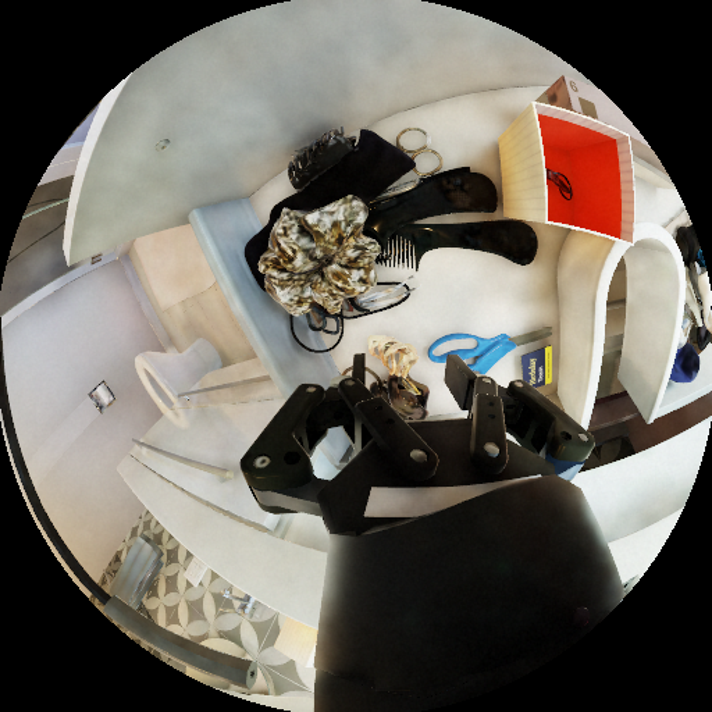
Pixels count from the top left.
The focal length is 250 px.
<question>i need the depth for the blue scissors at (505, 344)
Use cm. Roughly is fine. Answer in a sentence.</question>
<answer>From where the picture was taken, the blue scissors at (505, 344) is about 21 cm away.</answer>
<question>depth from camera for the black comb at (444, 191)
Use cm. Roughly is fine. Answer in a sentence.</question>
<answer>From where the picture was taken, the black comb at (444, 191) is about 16 cm away.</answer>
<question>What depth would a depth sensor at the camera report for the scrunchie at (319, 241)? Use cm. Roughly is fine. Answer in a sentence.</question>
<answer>The scrunchie at (319, 241) appears at a camera distance of 17 cm.</answer>
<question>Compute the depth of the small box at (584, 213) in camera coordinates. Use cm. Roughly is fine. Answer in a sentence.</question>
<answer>Looking through the camera, the small box at (584, 213) is about 11 cm away.</answer>
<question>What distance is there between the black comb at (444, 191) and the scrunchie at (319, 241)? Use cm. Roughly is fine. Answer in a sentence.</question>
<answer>The scrunchie at (319, 241) lies at a distance from the black comb at (444, 191) of about 11 cm.</answer>
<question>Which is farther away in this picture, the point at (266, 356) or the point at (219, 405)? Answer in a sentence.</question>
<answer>From the camera's viewpoint, the farther of the point at (266, 356) and the point at (219, 405) is the point at (219, 405).</answer>
